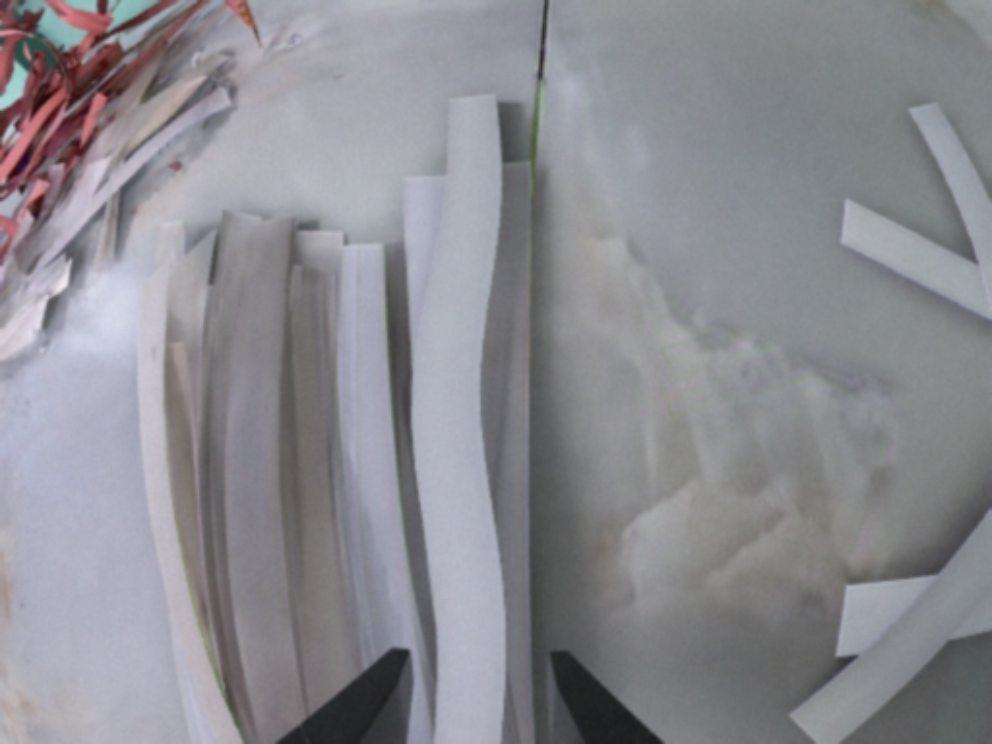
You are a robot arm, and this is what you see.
With the gripper as reference, the grey-beige strip at 318,646 sits to the left.
The up/down offset of the greyish-white strip offcuts at 55,179 from the tool axis, in the gripper's frame, is 7 inches up.
Relative to the gripper, point 870,589 is on the right.
For the TCP to aim directly at the white strip at 446,328, the required in-plane correction is 0 inches to the left and 3 inches up.
Between the greyish-taupe strip at 260,533 and the cream-white strip at 146,324, the closer to the fingers is the greyish-taupe strip.
To center point 190,481 on the tool axis, the gripper moves 4 inches to the left and 1 inch up.
Horizontally, the greyish-white strip offcuts at 55,179 are offset from the gripper to the left.
Aiming the tool tip at point 247,692 without moving forward requires 3 inches to the left and 1 inch down.
